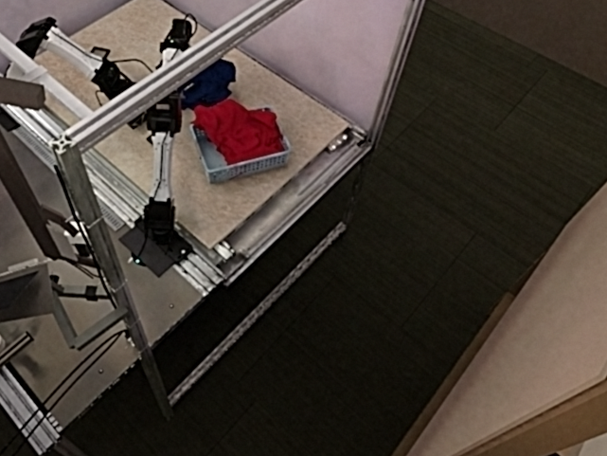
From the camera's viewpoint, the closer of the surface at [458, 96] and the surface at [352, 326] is the surface at [352, 326].
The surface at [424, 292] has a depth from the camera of 2.52 m.
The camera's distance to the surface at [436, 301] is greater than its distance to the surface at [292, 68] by 0.46 m.
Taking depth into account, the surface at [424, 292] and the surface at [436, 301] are 0.06 m apart.
